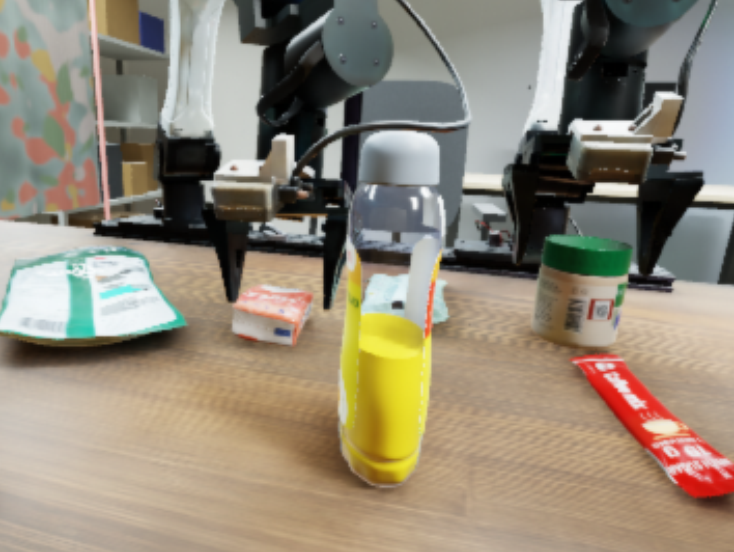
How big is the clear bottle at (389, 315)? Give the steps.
Actual span ≈ 13.7 cm
Edges: (379, 487), (398, 187)
Apparent span = sqrt((398 - 379)^2 + (487 - 187)^2) = 301 px
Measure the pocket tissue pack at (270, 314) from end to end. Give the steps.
Actual span ≈ 6.1 cm
Edges: (232, 308), (306, 320)
Apparent span = sqrt((306 - 232)^2 + (320 - 308)^2) = 75 px
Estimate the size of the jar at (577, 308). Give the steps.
Actual span ≈ 6.1 cm
Edges: (572, 348), (583, 274)
Apparent span = sqrt((583 - 572)^2 + (348 - 274)^2) = 75 px
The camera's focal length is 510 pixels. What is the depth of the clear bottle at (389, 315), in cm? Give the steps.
Depth = focal length * actual span / apparent span = 510 * 13.7 / 301 = 23.2 cm
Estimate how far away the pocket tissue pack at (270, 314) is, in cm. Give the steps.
Depth = focal length * actual span / apparent span = 510 * 6.1 / 75 = 41.5 cm
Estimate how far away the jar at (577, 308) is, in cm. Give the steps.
Depth = focal length * actual span / apparent span = 510 * 6.1 / 75 = 41.5 cm
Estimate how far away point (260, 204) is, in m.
0.33
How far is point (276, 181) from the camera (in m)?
0.34
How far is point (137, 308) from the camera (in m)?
0.43
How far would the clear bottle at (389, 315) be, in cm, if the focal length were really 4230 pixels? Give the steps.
Depth = focal length * actual span / apparent span = 4230 * 13.7 / 301 = 192.5 cm
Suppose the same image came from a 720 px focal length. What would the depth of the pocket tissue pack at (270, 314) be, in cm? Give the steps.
Depth = focal length * actual span / apparent span = 720 * 6.1 / 75 = 58.6 cm
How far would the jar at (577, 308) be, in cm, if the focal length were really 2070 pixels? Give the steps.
Depth = focal length * actual span / apparent span = 2070 * 6.1 / 75 = 168.4 cm
